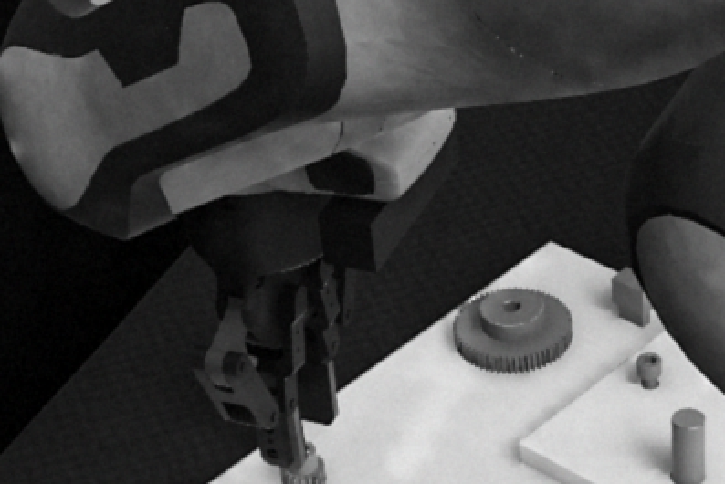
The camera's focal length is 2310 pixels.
Hey, how wide's the large grey gear @ 504,344? 6.1 centimeters
Distance of the grey peg @ 685,426 relative to the large grey gear @ 504,344? 15.3 centimeters
Find the distance between the grey peg @ 685,426 and the camera. 108.1 centimeters
